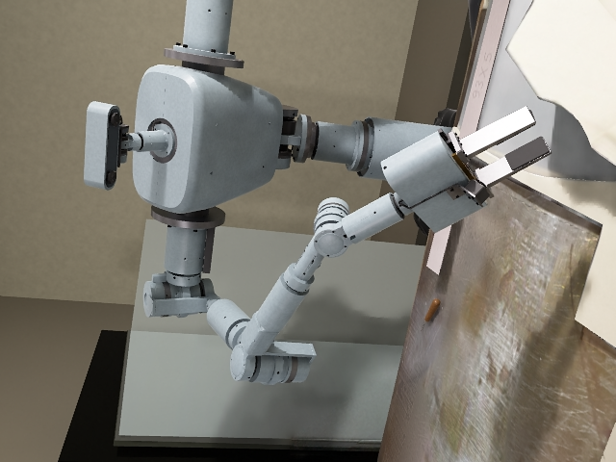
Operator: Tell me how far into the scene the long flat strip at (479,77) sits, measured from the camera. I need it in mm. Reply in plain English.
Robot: Around 1138mm.
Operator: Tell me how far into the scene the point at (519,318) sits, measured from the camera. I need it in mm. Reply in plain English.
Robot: Around 979mm.
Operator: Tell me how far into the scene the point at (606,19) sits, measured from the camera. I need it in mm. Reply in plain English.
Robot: Around 754mm.
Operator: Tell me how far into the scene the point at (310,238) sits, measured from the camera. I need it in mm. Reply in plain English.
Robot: Around 2369mm.
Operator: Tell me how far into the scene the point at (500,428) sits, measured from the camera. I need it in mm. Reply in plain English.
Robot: Around 1004mm.
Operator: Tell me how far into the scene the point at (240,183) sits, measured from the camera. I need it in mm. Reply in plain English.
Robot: Around 1314mm.
